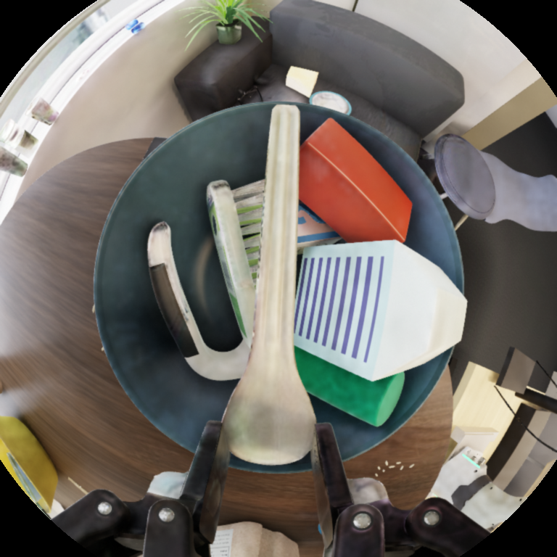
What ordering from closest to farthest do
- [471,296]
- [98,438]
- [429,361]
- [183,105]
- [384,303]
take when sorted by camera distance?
1. [384,303]
2. [429,361]
3. [98,438]
4. [183,105]
5. [471,296]

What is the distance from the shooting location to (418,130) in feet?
2.866

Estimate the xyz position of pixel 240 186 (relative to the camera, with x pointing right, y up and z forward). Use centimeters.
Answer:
(-2.3, 5.6, 12.9)

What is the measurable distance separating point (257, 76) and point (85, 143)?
0.853 meters

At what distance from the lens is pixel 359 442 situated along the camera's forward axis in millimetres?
88

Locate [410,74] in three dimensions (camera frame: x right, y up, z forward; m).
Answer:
(0.569, 0.878, 0.583)

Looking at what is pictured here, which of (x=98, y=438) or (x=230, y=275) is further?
(x=98, y=438)

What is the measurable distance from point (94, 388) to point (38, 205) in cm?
20.2

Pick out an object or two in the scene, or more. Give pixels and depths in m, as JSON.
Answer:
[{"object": "toy milk carton", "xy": [398, 326], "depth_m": 0.065}, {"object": "white brush", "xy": [245, 204], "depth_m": 0.101}, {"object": "chair", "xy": [466, 186], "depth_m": 0.821}, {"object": "pale yellow block", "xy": [298, 77], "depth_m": 0.792}, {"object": "beige spoon", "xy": [274, 399], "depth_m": 0.077}, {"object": "green plant", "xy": [231, 36], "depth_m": 0.580}]

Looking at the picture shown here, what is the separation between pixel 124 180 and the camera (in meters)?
0.146

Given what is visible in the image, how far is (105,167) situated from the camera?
0.145 meters

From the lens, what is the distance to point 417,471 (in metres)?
0.152

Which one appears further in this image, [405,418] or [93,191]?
[93,191]

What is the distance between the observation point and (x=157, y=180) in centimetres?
9.4

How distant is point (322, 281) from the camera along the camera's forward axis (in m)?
0.101

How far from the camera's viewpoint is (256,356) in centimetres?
7.5

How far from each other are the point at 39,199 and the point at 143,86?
85.3 cm

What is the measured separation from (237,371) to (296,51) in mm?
1322
